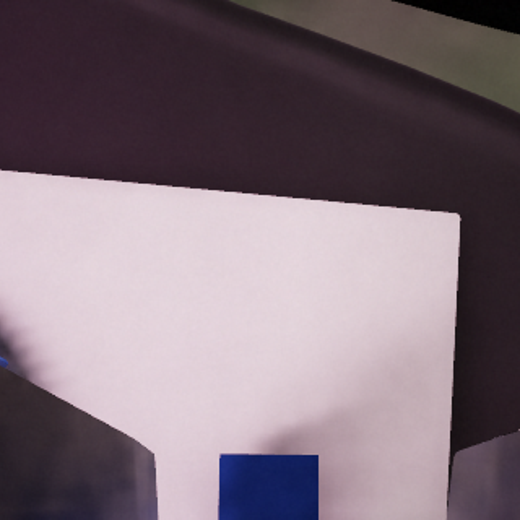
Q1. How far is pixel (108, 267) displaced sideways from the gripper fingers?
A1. About 27 millimeters left, I think.

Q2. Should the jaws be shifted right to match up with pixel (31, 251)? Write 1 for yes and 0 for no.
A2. 0

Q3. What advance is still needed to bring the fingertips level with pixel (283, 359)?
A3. Around 44 millimeters to go.

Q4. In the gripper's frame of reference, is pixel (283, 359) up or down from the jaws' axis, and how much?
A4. Move 12 millimeters down.

